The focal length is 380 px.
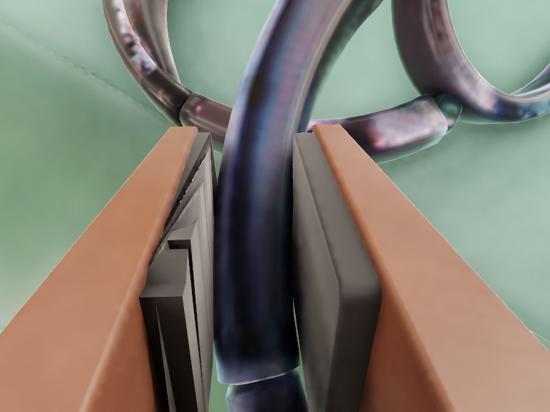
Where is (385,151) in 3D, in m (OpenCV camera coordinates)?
(0.036, -0.018, 0.128)

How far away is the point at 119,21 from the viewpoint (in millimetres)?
138

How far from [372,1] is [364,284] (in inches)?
2.88

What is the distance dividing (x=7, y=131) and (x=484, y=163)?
7.84 inches

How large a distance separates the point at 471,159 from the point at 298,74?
0.387 feet

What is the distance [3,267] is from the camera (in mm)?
147

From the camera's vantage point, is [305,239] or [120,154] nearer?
[305,239]

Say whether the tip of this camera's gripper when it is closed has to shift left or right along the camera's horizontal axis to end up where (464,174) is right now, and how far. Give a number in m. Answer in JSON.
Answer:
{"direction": "right", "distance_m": 0.077}

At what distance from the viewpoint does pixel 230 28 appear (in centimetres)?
17.2

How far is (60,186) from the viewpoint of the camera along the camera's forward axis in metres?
0.154

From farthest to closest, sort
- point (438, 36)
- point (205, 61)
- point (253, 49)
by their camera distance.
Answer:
point (205, 61)
point (438, 36)
point (253, 49)

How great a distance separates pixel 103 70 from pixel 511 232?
0.595ft

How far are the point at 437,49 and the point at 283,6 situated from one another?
0.235ft

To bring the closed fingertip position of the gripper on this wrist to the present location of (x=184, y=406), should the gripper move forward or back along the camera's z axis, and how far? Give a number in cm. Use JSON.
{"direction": "back", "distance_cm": 3.0}

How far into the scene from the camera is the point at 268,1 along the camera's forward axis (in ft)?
0.576

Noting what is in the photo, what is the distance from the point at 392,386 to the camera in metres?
0.027

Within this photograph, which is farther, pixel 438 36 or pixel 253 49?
pixel 438 36

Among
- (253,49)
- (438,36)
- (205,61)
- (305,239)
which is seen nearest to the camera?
(305,239)

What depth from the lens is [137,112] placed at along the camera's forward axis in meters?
0.161

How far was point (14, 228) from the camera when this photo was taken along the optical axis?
150 mm

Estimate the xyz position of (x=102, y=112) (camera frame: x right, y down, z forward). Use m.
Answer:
(-0.075, -0.040, 0.162)

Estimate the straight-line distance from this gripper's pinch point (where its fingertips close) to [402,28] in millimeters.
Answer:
97

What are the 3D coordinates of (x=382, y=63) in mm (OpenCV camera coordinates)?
(46, -61, 167)

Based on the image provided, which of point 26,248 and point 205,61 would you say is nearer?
point 26,248

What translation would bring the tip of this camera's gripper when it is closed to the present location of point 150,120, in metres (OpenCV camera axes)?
(-0.050, -0.036, 0.096)

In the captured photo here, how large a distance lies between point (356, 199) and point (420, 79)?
0.368 ft

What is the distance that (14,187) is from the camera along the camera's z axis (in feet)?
0.506
